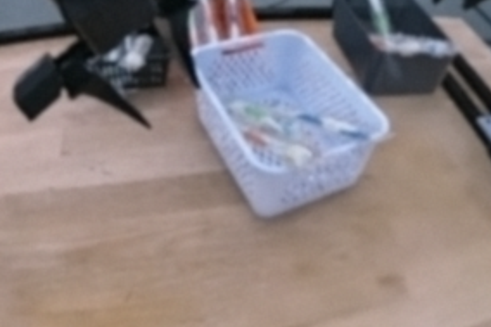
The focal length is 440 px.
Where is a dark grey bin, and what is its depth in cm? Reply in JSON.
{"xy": [369, 63], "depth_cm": 57.0}
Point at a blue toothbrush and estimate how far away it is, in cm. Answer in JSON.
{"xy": [332, 127], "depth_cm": 42.7}
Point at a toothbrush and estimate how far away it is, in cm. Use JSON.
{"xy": [299, 161], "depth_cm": 34.8}
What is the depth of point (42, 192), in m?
0.41
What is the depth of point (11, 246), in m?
0.36
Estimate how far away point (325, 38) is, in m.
0.69
